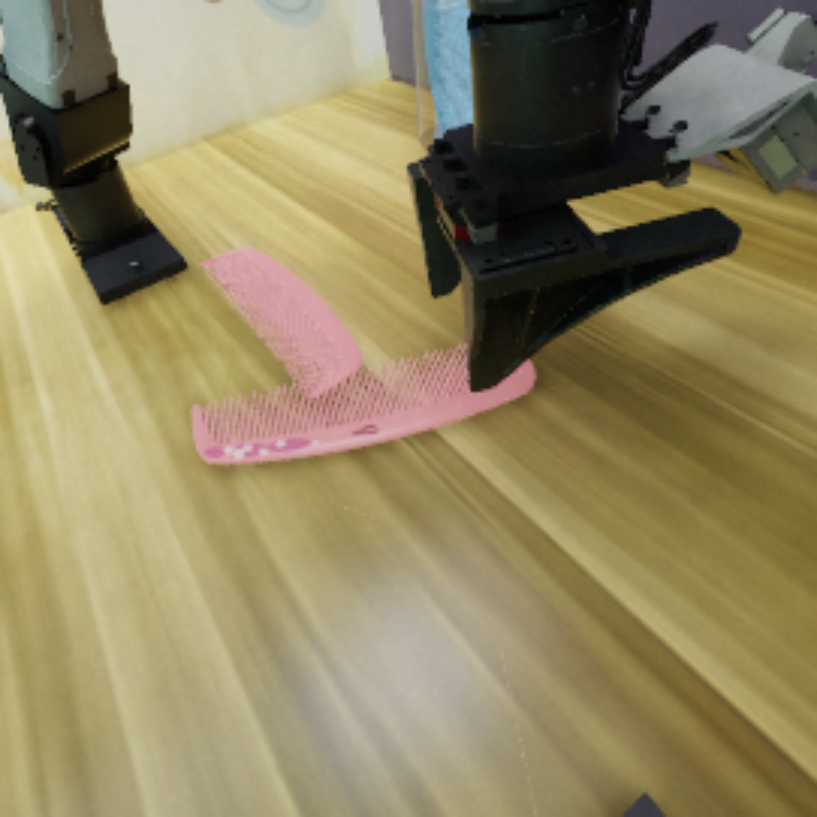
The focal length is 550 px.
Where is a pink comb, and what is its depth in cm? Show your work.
Pixel: (299, 441)
Edges: (196, 444), (533, 368)
Span in the image = √((533 - 196)² + (444 - 368)²) = 345 px
True span ≈ 19.2 cm
Distance = focal length · true span / span in the image = 550 · 19.2 / 345 = 30.6 cm
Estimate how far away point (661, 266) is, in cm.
21.6
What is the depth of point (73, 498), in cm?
29.6
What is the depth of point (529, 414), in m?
0.292
